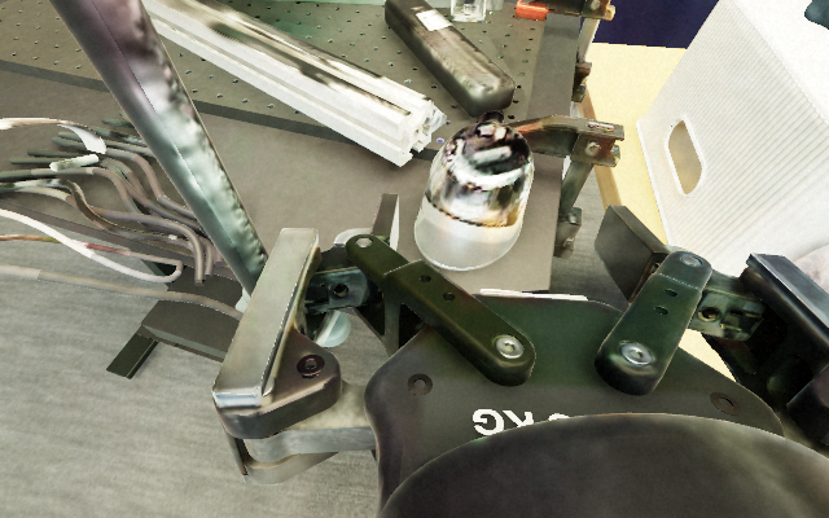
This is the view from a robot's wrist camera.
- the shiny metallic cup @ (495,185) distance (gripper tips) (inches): 1.6
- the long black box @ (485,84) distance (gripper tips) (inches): 6.9
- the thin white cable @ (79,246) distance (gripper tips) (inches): 9.1
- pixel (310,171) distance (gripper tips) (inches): 7.0
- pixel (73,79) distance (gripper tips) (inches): 16.8
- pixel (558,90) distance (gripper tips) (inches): 10.6
